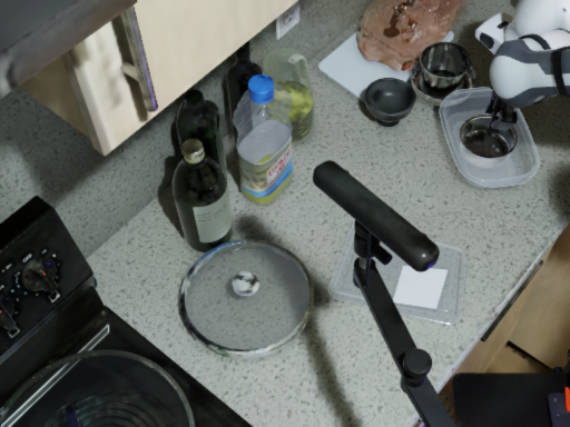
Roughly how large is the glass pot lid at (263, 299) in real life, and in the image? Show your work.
True span ≈ 22.5 cm
Edge pixels: (180, 299), (313, 299)
Apparent span = 313 - 180 = 133 px
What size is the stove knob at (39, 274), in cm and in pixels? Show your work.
True span ≈ 4.8 cm
Edge pixels: (22, 274), (55, 274)
Apparent span = 55 - 22 = 33 px
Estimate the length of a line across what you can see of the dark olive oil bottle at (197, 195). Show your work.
True span ≈ 9.1 cm
Edge pixels: (174, 201), (228, 188)
Apparent span = sqrt((228 - 174)^2 + (201 - 188)^2) = 56 px
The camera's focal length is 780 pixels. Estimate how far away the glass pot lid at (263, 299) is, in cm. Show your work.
Distance from the camera = focal length * true span / apparent span = 780 * 22.5 / 133 = 132.0 cm
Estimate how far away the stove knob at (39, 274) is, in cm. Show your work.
Distance from the camera = focal length * true span / apparent span = 780 * 4.8 / 33 = 113.5 cm
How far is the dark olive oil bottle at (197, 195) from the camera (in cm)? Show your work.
Distance from the camera = focal length * true span / apparent span = 780 * 9.1 / 56 = 126.8 cm
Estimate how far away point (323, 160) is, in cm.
152.6
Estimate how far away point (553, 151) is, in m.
1.53
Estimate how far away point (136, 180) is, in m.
1.40
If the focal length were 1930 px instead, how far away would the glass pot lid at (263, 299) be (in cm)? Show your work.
Distance from the camera = focal length * true span / apparent span = 1930 * 22.5 / 133 = 326.5 cm
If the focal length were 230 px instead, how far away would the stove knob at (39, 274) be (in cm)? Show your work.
Distance from the camera = focal length * true span / apparent span = 230 * 4.8 / 33 = 33.5 cm
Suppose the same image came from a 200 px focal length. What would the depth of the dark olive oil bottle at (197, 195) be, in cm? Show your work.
Distance from the camera = focal length * true span / apparent span = 200 * 9.1 / 56 = 32.5 cm
